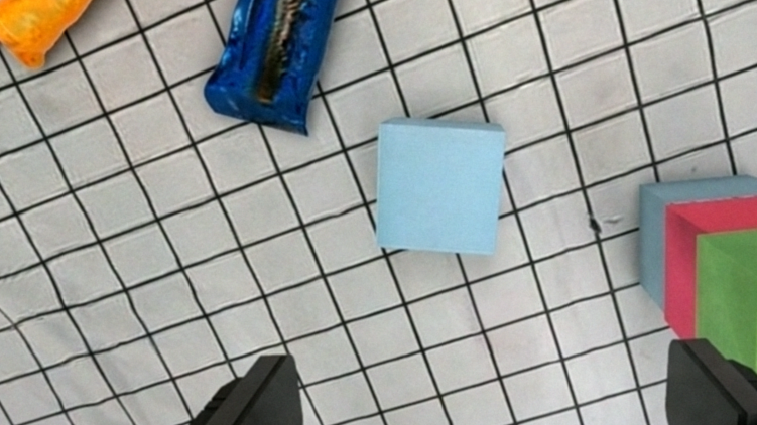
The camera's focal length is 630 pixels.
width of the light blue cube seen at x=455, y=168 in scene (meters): 0.070
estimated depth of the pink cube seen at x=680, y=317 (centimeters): 34.3
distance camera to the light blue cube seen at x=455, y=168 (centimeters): 35.1
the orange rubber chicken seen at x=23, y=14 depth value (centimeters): 37.3
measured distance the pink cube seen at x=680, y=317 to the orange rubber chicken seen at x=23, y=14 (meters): 0.421
